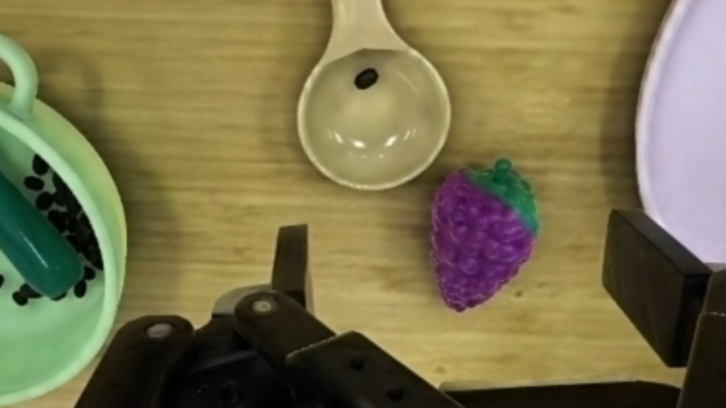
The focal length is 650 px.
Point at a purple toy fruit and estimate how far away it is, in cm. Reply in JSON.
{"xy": [505, 221], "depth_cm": 27.8}
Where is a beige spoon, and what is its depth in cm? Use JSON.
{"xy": [393, 116], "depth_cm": 29.9}
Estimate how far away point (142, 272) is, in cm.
33.8
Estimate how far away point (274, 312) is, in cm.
11.6
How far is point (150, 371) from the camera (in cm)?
10.3
